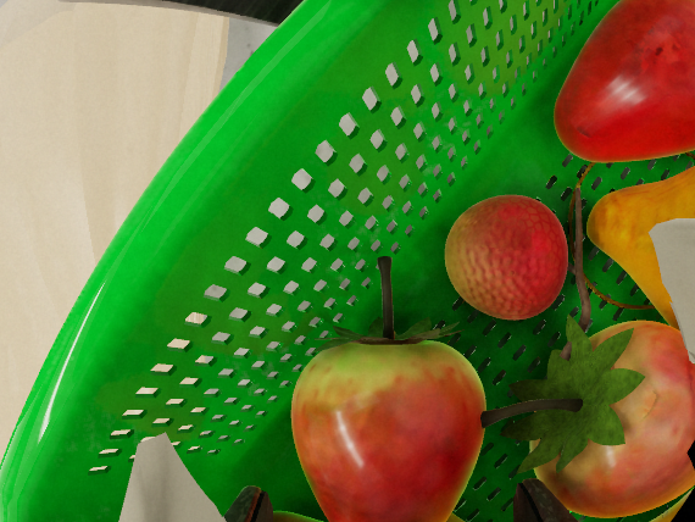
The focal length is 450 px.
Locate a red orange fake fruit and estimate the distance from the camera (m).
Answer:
(368, 423), 0.095 m

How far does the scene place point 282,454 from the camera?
0.531 ft

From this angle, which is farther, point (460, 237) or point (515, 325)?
point (515, 325)

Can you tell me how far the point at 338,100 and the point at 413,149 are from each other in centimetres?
3.6

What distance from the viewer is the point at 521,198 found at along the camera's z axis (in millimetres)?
123

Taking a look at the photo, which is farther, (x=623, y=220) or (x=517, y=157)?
(x=517, y=157)

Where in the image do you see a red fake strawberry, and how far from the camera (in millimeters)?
(656, 100), 106 millimeters

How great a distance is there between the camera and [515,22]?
0.107m

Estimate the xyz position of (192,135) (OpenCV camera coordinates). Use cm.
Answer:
(-2.7, -2.2, 7.3)

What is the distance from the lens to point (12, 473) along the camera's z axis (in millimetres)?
75

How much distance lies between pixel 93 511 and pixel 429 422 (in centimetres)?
9.5

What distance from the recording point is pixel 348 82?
7.8cm

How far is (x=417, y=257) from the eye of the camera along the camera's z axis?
6.11 inches

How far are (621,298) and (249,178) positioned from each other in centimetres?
13.6

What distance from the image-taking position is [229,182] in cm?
7.3

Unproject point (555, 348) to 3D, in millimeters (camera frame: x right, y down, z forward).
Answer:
(74, 31, 145)

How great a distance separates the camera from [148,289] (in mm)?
74

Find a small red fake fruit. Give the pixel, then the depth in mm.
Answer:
(495, 264), 117 mm
